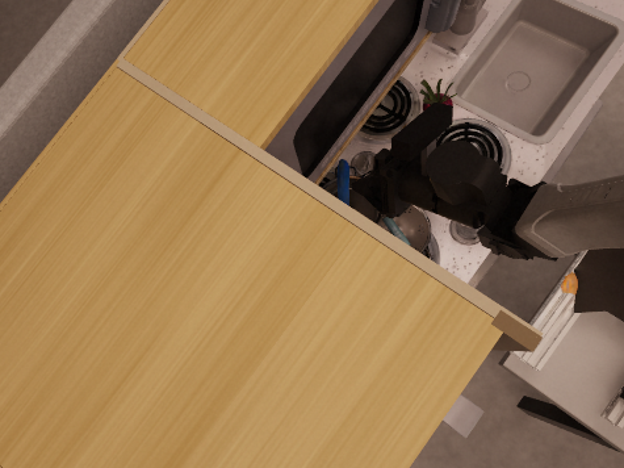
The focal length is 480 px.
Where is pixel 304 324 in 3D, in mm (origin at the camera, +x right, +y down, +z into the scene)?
(-7, 63, 337)

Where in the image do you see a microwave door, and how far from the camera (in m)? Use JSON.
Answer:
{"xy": [378, 62], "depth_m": 0.535}

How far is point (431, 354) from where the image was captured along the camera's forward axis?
1.072ft

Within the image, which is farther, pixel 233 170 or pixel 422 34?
pixel 422 34

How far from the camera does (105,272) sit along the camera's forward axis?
357 millimetres

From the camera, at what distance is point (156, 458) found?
324 millimetres

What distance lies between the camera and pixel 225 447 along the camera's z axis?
0.323 meters

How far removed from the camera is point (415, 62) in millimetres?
868

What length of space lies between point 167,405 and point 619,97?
1.562m

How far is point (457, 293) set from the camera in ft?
1.100

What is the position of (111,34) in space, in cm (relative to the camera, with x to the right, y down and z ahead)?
(-21.3, -21.2, 47.9)

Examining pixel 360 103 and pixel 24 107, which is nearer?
pixel 24 107

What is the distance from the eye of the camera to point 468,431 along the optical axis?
0.389 m

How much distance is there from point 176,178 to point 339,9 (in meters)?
0.191

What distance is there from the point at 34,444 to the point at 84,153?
0.231 metres

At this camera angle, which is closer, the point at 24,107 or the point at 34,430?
the point at 34,430

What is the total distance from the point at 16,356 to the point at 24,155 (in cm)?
23.0

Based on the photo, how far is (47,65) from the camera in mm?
440
